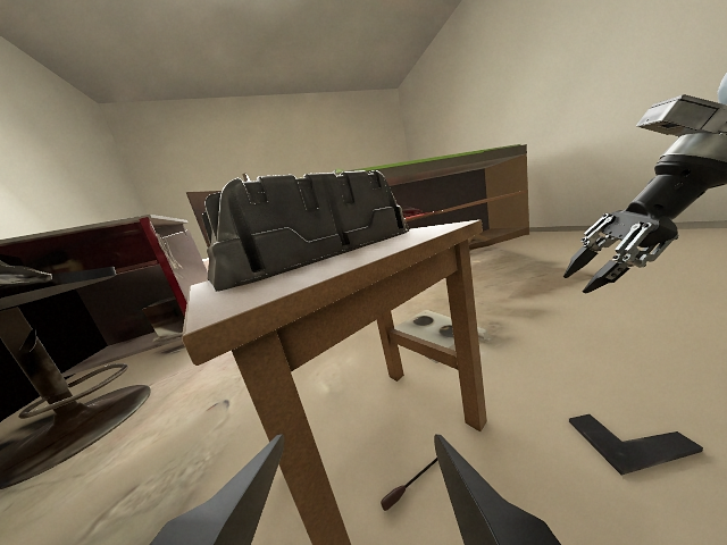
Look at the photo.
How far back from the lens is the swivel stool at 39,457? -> Somewhere near 67.0 centimetres.
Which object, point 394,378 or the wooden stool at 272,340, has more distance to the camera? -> Probably point 394,378.
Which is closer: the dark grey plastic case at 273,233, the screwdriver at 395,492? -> I'd say the dark grey plastic case.
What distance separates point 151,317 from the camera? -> Point 151,317 sits about 128.5 centimetres away.
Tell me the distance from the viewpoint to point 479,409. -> Somewhere near 46.7 centimetres.
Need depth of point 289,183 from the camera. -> Roughly 30.6 centimetres.
